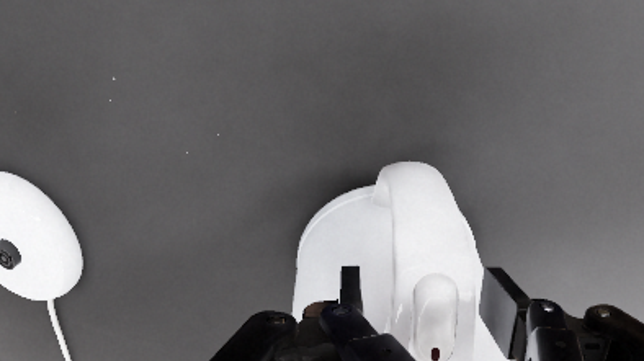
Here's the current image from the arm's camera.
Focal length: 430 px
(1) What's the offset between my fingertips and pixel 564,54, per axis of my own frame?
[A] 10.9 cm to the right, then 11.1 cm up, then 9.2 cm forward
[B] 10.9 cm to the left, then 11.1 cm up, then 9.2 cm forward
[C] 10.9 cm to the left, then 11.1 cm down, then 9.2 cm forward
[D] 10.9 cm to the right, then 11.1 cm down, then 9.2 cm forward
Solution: [A]
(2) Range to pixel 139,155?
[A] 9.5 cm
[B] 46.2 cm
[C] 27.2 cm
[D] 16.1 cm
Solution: [C]
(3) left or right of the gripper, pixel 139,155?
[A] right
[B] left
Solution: [B]
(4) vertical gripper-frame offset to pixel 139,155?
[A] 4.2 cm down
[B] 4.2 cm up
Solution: [B]
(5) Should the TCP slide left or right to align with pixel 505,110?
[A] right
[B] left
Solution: [A]
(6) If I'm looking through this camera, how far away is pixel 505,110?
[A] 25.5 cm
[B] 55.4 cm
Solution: [A]
